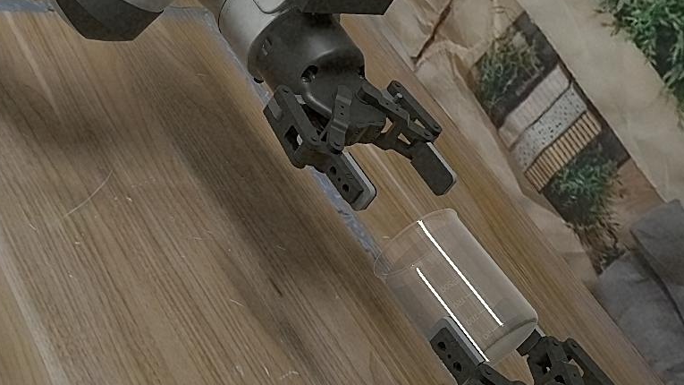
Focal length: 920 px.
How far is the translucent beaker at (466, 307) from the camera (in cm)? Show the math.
Real size ≈ 11.0 cm
Edges: (403, 229), (506, 357)
Size in pixels = √((506 - 403)² + (357 - 229)²) = 164 px
Distance from the camera = focal length × real size / size in pixels = 920 × 11.0 / 164 = 61.7 cm
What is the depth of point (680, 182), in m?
0.925
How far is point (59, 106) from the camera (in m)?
0.821
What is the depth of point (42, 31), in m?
0.882
